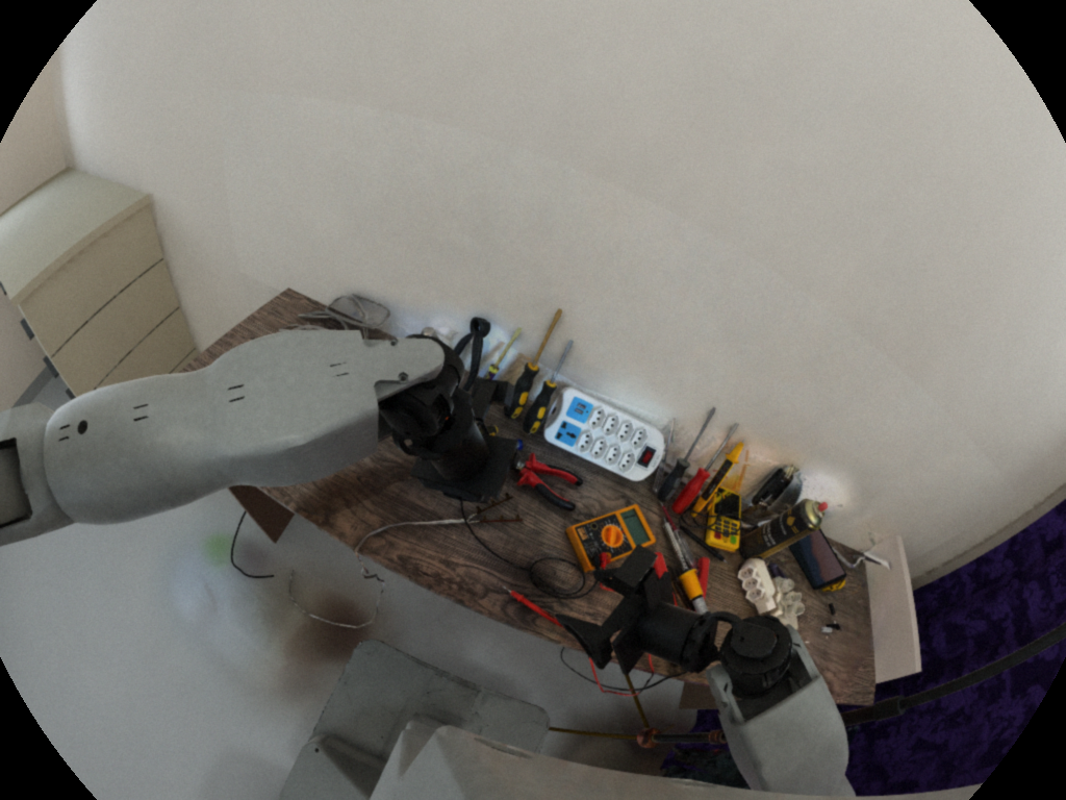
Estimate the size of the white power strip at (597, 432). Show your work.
Actual size ≈ 20.1 cm
Endpoints: (549, 409), (659, 462)
Apparent size = √((659 - 549)² + (462 - 409)²) = 122 px
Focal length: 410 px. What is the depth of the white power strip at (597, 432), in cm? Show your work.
Distance = focal length · actual size / apparent size = 410 · 20.1 / 122 = 67.5 cm
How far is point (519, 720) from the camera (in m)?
0.76
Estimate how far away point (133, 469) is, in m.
0.17
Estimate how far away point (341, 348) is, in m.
0.26
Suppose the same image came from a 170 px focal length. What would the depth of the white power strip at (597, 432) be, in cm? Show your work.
Distance = focal length · actual size / apparent size = 170 · 20.1 / 122 = 28.0 cm
